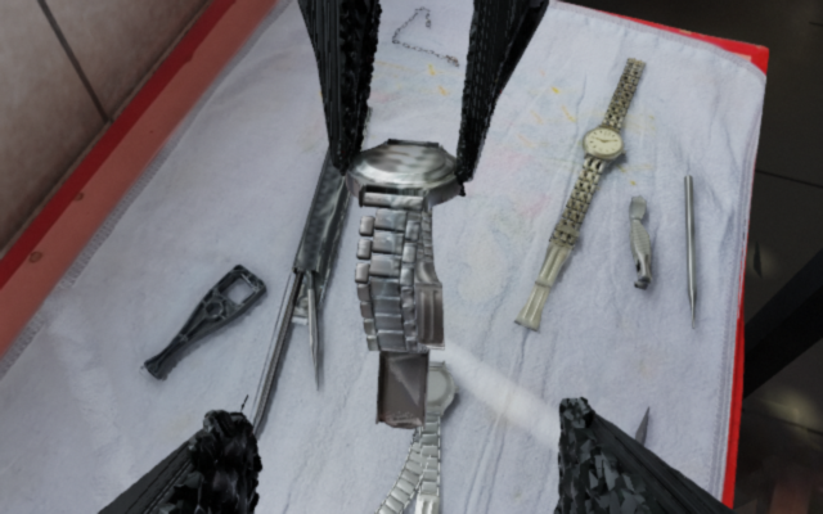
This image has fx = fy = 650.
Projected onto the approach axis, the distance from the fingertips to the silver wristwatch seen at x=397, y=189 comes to 0.10 m.
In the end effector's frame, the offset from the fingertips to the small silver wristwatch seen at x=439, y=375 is 0.02 m right, 0.14 m down and 0.19 m forward.
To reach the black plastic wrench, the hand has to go left.
